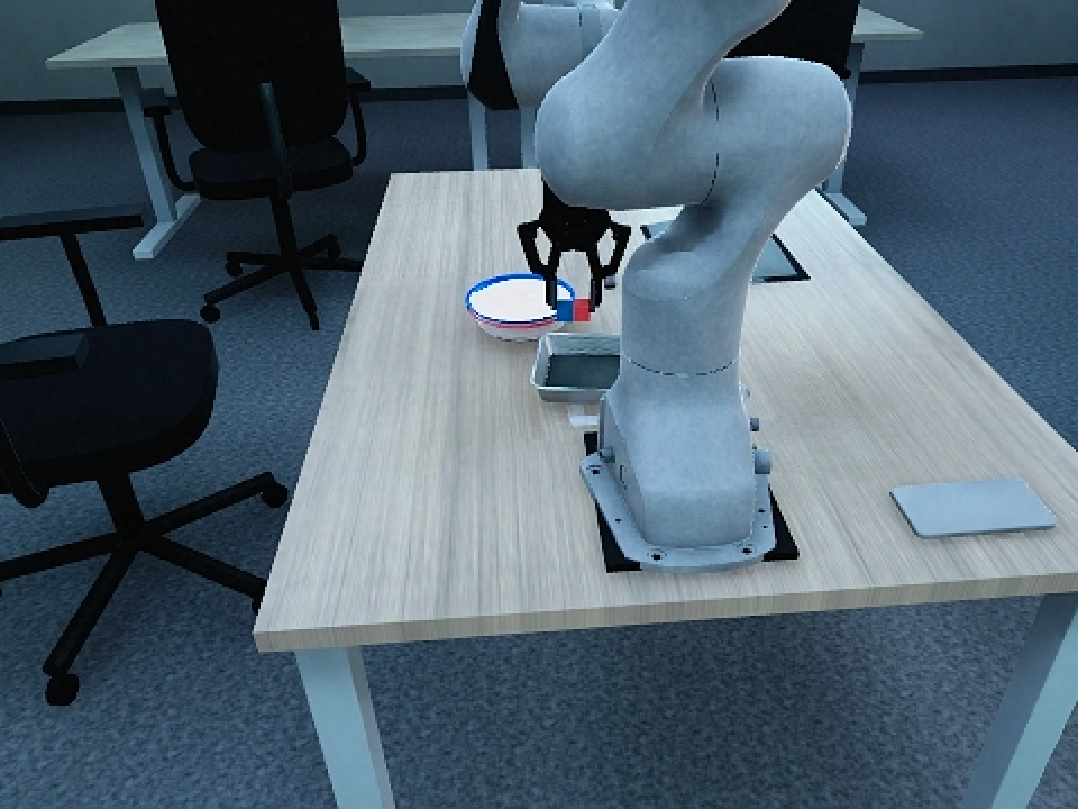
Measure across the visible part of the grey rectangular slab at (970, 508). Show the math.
True span ≈ 13.6 cm
Edges: (900, 514), (1041, 503)
Span in pixels = √((1041 - 900)² + (514 - 503)²) = 141 px
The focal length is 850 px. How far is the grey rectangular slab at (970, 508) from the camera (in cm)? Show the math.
Depth = focal length × true span / span in pixels = 850 × 13.6 / 141 = 82.0 cm
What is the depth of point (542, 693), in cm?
152.8
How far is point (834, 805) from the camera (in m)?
1.339
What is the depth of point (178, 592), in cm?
175.5
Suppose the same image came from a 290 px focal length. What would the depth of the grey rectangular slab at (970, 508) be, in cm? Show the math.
Depth = focal length × true span / span in pixels = 290 × 13.6 / 141 = 28.0 cm
